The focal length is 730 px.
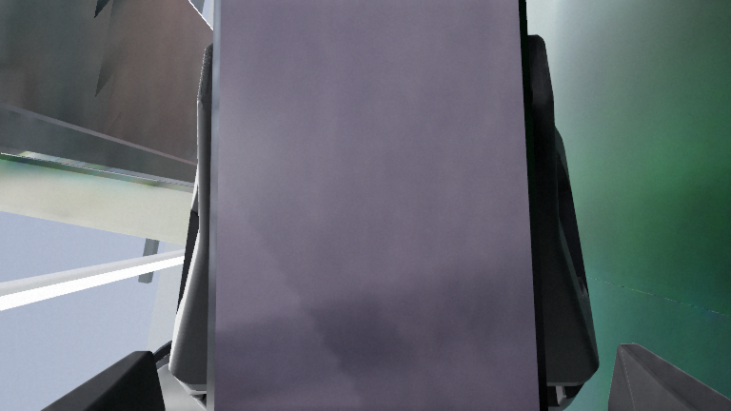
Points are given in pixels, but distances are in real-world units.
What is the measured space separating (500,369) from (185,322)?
7.3cm

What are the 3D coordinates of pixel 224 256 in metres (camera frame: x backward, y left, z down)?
(-0.115, 0.022, 0.008)

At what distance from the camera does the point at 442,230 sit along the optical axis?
0.115 metres

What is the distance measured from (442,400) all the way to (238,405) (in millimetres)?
31

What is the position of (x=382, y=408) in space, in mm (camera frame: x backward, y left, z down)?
(-111, -3, 31)

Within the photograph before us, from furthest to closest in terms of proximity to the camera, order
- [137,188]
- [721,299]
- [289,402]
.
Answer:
[137,188]
[721,299]
[289,402]

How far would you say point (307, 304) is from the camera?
0.373 ft

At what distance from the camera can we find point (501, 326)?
0.112 metres

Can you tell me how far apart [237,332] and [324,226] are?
0.021 meters

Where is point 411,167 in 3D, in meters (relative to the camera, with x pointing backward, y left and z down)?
(-0.117, -0.007, -0.006)

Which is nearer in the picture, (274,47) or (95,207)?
(274,47)

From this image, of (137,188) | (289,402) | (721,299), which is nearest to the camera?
(289,402)

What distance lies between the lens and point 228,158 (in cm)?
11.8

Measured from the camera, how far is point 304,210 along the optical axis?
0.116 metres

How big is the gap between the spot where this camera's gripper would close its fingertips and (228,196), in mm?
38

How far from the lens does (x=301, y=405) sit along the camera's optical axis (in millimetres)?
111

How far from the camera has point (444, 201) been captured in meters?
0.116

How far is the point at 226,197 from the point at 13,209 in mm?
510

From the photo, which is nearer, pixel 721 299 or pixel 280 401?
pixel 280 401

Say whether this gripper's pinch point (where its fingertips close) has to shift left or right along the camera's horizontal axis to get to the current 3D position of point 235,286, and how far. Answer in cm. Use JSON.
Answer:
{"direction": "left", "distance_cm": 2.3}

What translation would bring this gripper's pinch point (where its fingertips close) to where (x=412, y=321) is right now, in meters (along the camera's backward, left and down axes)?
(0.003, -0.004, -0.009)

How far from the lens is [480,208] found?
0.115 m

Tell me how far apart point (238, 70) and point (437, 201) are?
0.128 ft

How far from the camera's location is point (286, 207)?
11.6cm

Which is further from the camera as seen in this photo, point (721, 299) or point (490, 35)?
point (721, 299)
